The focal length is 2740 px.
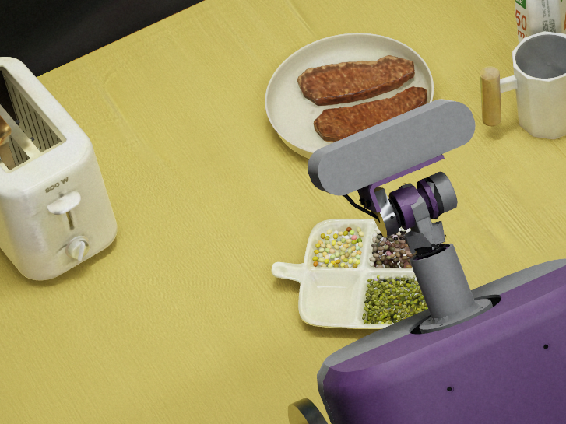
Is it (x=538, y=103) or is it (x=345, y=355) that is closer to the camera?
(x=345, y=355)

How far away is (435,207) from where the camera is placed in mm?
2520

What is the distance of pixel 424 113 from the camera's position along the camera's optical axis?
250.6 centimetres

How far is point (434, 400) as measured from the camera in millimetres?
2461

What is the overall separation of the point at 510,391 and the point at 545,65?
36.06 inches

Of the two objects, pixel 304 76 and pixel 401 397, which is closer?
pixel 401 397

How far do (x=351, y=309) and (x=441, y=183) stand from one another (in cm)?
65.9

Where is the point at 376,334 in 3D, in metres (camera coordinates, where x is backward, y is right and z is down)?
(-2.595, 0.089, 0.117)

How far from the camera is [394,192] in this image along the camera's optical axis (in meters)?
2.523

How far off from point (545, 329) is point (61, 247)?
0.899 m

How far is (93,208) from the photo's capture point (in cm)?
321.5

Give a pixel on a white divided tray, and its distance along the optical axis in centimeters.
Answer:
(344, 308), 316.8 centimeters

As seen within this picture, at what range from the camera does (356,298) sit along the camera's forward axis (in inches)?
124.45

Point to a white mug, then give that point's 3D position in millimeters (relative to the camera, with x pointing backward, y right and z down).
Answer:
(558,98), at (-3253, 327, -135)

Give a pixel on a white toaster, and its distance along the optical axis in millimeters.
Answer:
[22, 204], 3152 millimeters

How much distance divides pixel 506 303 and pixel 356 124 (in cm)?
85.6

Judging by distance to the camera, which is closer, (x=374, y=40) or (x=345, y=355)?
(x=345, y=355)

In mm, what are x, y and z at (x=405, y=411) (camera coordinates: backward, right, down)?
(-2460, 110, 180)

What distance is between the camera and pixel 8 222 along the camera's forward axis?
3183mm

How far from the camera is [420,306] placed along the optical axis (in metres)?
3.145
